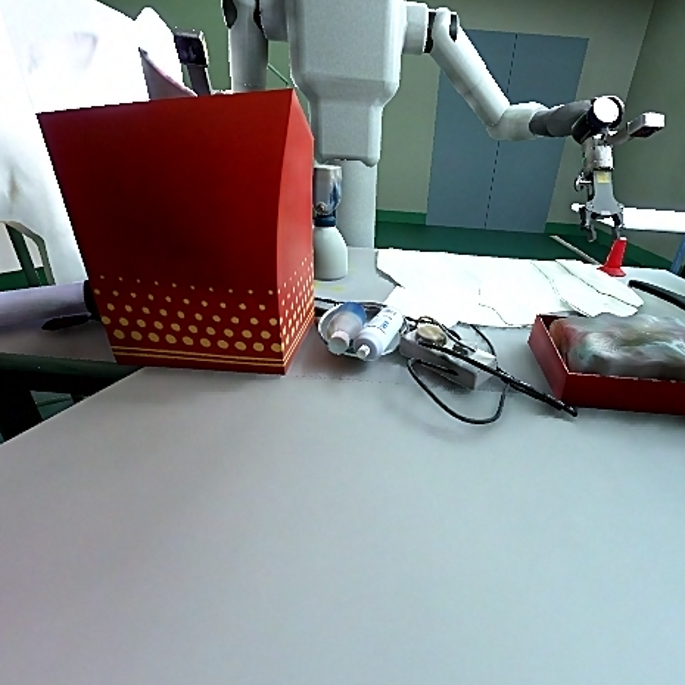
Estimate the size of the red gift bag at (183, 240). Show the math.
Real size ≈ 27.9 cm
Edges: (172, 98), (194, 369)
Size in the image = √((194 - 172)² + (369 - 98)²) = 272 px
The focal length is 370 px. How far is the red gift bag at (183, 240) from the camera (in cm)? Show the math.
Depth = focal length × real size / size in the image = 370 × 27.9 / 272 = 38.0 cm
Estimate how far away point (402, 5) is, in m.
0.832
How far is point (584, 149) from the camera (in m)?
0.811
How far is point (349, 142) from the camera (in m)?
0.933
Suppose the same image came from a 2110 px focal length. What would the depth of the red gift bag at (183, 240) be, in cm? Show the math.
Depth = focal length × real size / size in the image = 2110 × 27.9 / 272 = 216.4 cm
